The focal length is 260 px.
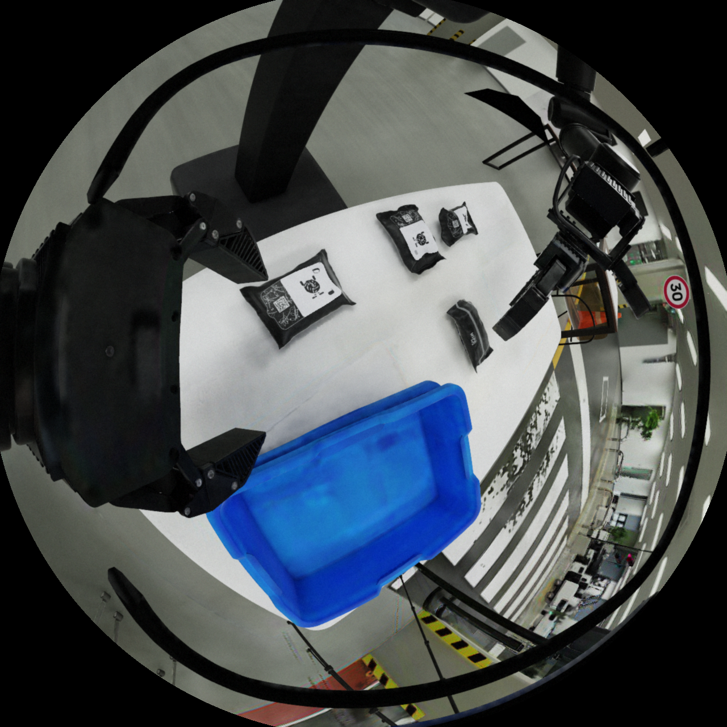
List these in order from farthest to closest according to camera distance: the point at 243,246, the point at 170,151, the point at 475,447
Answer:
the point at 170,151, the point at 475,447, the point at 243,246

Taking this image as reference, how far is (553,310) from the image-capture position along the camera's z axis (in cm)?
75.9

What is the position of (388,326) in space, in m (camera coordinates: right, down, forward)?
(0.040, -0.058, 0.399)

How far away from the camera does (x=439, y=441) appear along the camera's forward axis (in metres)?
0.353

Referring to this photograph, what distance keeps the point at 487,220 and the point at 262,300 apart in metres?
0.623

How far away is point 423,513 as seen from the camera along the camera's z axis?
362mm

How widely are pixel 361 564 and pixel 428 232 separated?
531 millimetres

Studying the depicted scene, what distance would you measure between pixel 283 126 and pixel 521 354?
0.849m

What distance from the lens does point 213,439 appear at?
13.7 cm

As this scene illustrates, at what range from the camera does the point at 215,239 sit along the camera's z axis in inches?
3.94

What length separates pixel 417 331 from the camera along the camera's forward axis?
0.426m

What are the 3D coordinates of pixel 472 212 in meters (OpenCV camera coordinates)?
(0.277, -0.386, 0.538)

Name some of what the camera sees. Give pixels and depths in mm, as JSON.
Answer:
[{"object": "black packet", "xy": [280, 306], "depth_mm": 285}, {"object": "blue tray", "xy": [353, 481], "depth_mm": 317}]

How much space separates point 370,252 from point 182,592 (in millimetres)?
1669

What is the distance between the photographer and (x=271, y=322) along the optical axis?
28.8 cm

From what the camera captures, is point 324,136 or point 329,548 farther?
point 324,136

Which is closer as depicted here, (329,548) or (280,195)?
(329,548)

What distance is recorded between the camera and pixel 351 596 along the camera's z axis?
239mm
